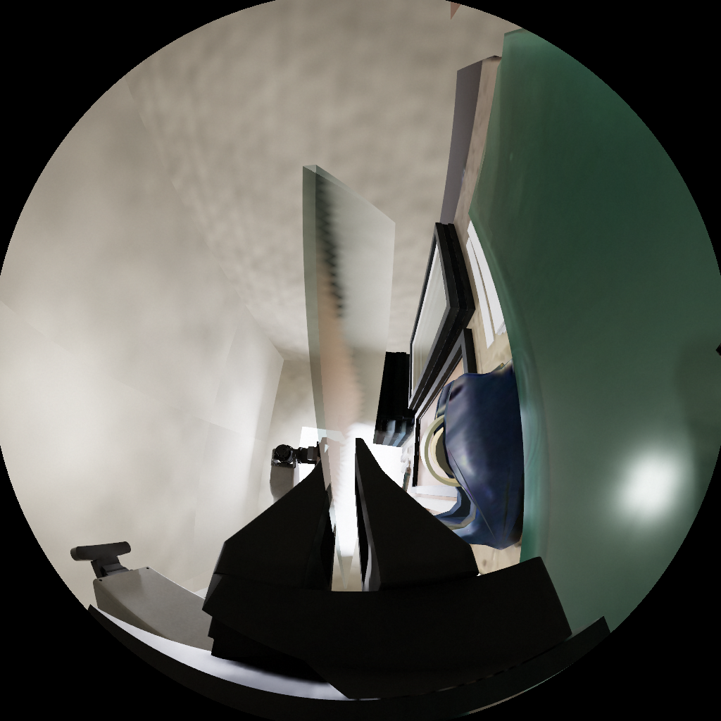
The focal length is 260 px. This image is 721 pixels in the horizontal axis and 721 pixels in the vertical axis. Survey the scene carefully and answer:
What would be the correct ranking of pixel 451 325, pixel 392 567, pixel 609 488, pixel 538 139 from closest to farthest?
1. pixel 392 567
2. pixel 609 488
3. pixel 538 139
4. pixel 451 325

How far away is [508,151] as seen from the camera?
171 mm

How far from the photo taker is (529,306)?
178mm

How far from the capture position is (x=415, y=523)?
4.8cm

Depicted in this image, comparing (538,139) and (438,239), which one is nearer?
(538,139)

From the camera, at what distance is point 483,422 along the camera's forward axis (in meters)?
0.243

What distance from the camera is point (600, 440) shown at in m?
0.088

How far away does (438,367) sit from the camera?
670mm

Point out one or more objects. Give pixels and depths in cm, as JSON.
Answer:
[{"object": "tape roll", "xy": [440, 419], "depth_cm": 25.8}, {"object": "glass pane", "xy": [360, 300], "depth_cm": 8.7}]

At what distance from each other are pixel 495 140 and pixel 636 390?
302 millimetres

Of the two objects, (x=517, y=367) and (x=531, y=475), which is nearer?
(x=531, y=475)

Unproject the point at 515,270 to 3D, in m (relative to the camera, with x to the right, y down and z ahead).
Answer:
(0.146, -0.085, 0.200)

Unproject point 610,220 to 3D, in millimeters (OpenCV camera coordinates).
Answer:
(135, -76, 75)

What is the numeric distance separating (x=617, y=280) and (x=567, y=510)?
0.132 metres

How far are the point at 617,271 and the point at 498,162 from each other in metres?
0.216

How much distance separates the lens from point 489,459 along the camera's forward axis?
23.4 cm

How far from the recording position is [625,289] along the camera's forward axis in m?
0.074

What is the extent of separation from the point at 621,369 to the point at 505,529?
234mm
